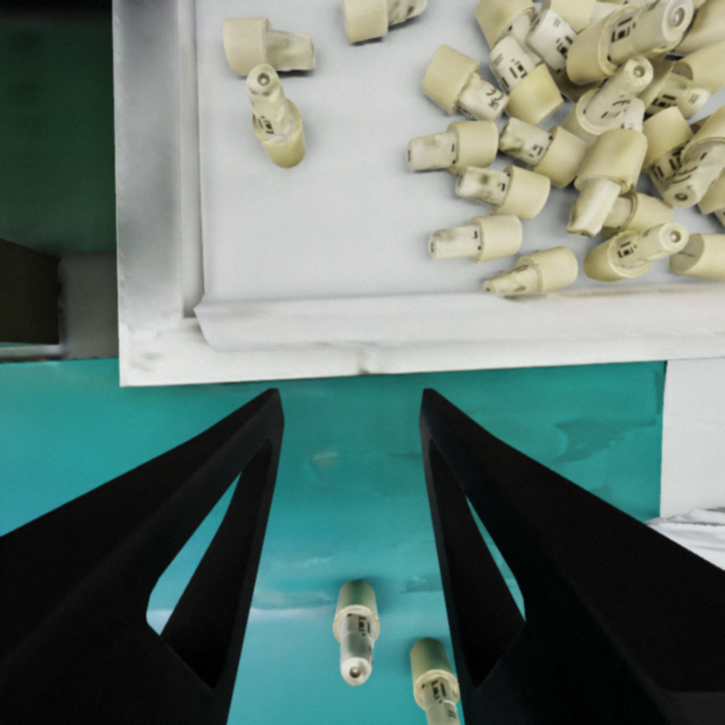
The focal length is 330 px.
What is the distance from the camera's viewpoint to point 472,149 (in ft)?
0.486

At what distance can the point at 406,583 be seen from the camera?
17.6 centimetres

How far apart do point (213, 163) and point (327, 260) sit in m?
0.076

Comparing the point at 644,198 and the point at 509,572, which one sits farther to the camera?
the point at 509,572

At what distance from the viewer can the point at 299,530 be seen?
17.4 cm

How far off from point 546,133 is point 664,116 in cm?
5.4

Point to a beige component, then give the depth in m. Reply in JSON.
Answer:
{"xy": [609, 155], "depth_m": 0.134}

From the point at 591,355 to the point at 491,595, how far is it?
0.124 metres

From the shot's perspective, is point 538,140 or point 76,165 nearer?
point 538,140

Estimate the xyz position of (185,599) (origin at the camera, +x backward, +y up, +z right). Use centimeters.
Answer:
(-6.9, -5.0, -3.8)

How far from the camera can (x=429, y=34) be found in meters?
0.167

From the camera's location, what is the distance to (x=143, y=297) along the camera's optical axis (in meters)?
0.148

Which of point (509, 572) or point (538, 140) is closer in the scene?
point (538, 140)

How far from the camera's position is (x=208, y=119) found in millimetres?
166

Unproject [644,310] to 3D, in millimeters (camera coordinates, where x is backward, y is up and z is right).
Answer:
(-144, 23, 124)

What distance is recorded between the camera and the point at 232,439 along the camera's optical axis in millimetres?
64

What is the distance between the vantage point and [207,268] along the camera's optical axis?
165mm
